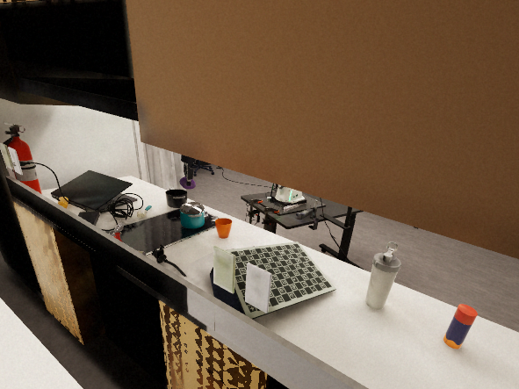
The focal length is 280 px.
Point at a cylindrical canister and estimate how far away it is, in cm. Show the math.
Position in the image: (463, 320)
Edges: (449, 346), (469, 306)
Size in pixels = sqrt((469 - 449)^2 + (346 - 306)^2) = 45 px
Physical size ≈ 14.2 cm
Distance = focal length * physical size / size in pixels = 280 * 14.2 / 45 = 88.4 cm
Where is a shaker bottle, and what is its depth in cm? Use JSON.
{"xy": [388, 269], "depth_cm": 89.2}
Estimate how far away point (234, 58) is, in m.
0.499
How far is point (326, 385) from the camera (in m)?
0.629
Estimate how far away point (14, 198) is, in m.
1.417
